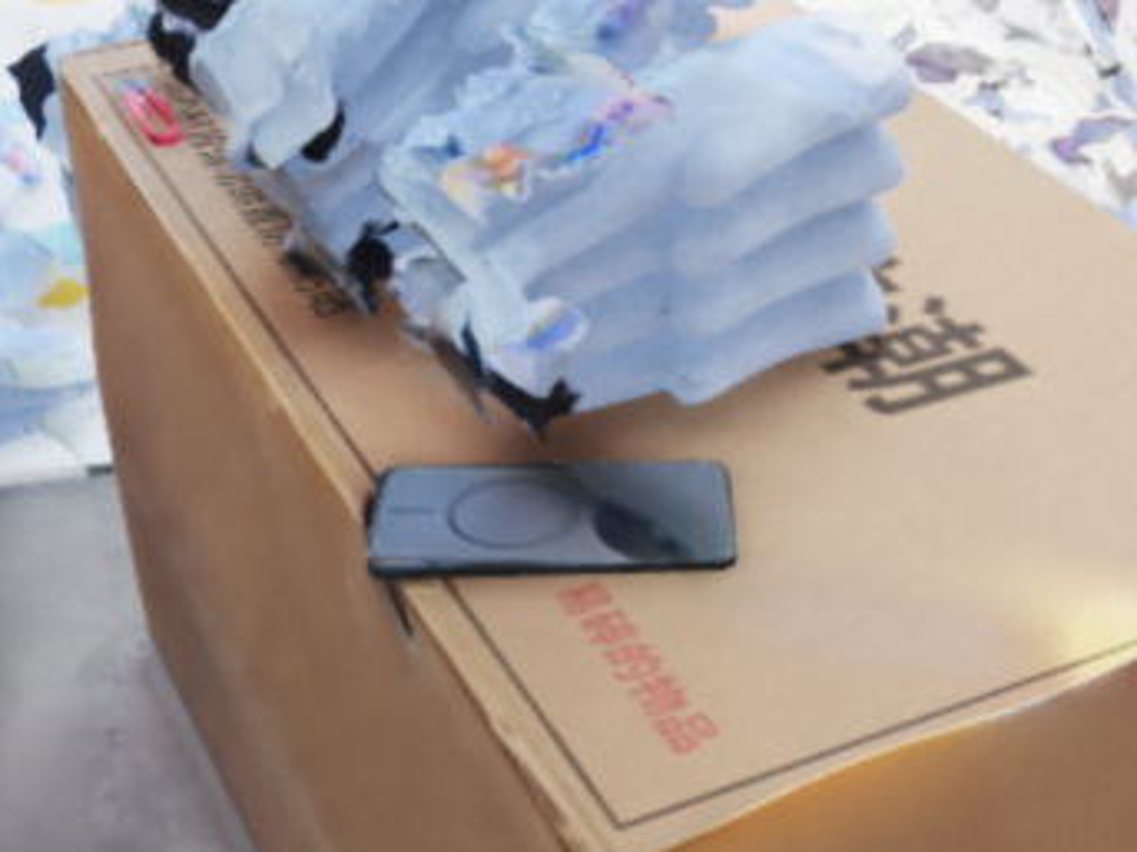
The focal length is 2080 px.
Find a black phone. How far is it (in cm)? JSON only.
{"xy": [578, 522], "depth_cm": 88.1}
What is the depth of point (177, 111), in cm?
124.7
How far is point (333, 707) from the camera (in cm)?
100.2
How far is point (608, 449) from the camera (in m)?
0.94
